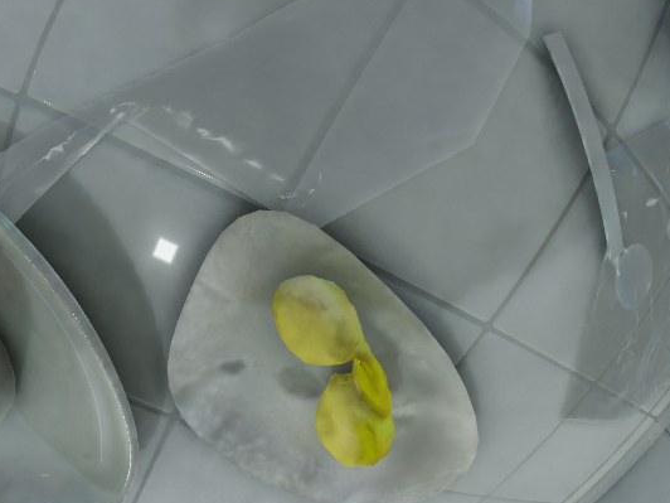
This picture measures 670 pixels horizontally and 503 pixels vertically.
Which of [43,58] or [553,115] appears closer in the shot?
[43,58]

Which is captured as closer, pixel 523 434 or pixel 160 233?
pixel 160 233

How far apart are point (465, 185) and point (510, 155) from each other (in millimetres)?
24

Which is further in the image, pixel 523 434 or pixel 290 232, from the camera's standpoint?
pixel 523 434

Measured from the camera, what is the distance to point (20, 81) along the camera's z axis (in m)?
0.11

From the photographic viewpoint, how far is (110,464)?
160mm

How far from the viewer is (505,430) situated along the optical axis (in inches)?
8.49

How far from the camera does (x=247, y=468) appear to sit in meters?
0.18

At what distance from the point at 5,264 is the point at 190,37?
0.379 feet

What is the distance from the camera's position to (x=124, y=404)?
0.13 metres

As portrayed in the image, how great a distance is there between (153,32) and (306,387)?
0.16 meters

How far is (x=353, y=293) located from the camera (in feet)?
0.52

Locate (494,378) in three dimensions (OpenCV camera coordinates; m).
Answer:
(0.084, 0.066, 0.196)

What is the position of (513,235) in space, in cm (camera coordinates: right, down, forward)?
(7.7, -0.8, 16.6)

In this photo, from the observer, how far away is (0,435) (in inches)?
6.32

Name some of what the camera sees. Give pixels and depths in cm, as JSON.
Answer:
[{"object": "white utensil", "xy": [608, 219], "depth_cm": 15.5}, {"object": "clear plastic bag", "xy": [655, 329], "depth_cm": 19.4}, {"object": "clear plastic wrap", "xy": [286, 143], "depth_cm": 13.3}]

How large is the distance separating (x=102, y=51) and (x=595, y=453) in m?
0.39

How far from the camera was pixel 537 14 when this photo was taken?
0.432 feet
